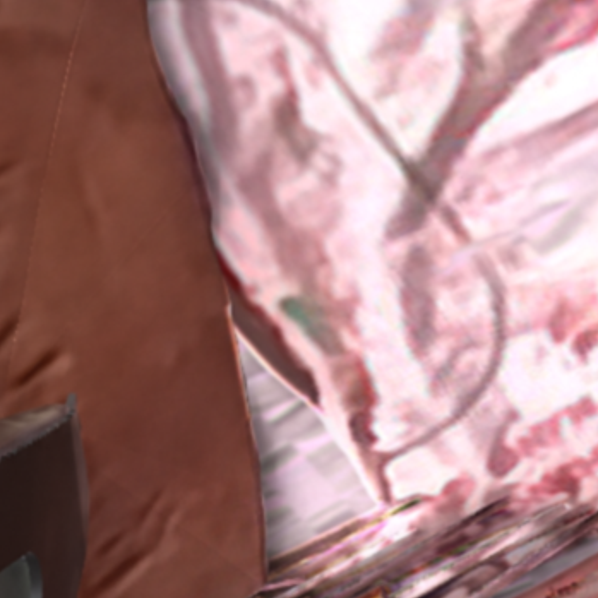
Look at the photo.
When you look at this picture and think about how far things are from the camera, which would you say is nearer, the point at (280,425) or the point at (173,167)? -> point at (173,167)
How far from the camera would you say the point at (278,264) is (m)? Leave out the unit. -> 0.258
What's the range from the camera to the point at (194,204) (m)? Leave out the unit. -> 0.241
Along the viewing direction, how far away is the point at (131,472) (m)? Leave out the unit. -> 0.266
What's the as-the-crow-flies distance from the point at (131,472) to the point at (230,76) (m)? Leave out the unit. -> 0.100
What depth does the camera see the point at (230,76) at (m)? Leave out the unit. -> 0.231
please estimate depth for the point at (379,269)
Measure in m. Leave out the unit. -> 0.261
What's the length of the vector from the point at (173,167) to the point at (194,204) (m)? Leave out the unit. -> 0.012
